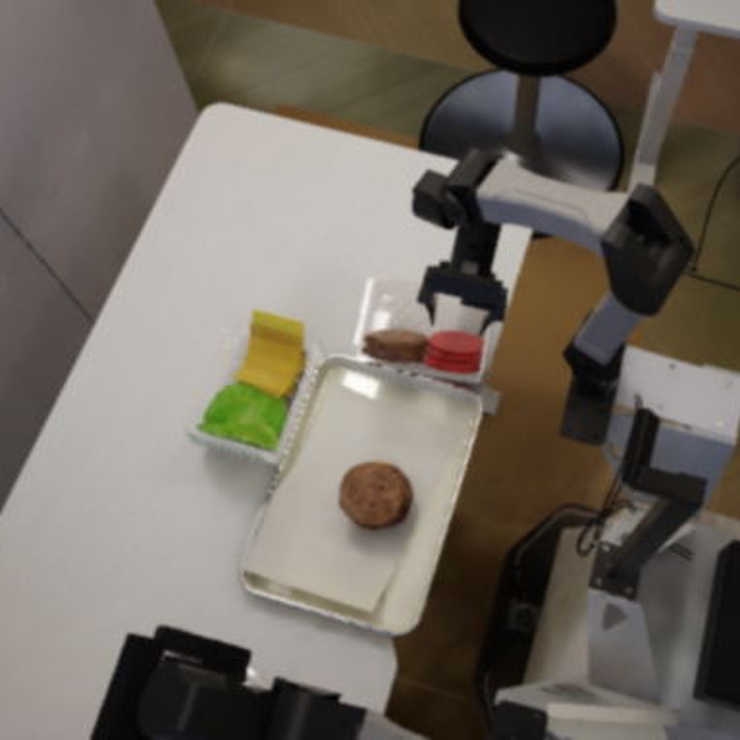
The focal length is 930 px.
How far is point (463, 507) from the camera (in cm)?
217.8
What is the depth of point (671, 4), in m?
1.699
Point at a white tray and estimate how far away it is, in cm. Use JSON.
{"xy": [440, 503], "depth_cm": 133.3}
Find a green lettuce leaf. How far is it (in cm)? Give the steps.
Location: (251, 401)
Opposite edges: (210, 401), (281, 411)
Apparent size = √((281 − 210)² + (411 − 401)²) = 72 px
Actual size ≈ 10.6 cm
Depth = focal length × actual size ÷ apparent size = 930 × 10.6 ÷ 72 = 136.9 cm
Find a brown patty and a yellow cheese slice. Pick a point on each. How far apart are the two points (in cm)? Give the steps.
Brown patty: pixel (374, 488), depth ≈ 127.2 cm
Yellow cheese slice: pixel (264, 340), depth ≈ 136.9 cm
Difference in the image plane ≈ 26.7 cm
Depth difference = 136.9 − 127.2 = 9.7 cm
Total distance = √(difference in the image plane² + depth difference²) = √(26.7² + 9.7²) = 28.4 cm
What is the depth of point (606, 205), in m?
1.044
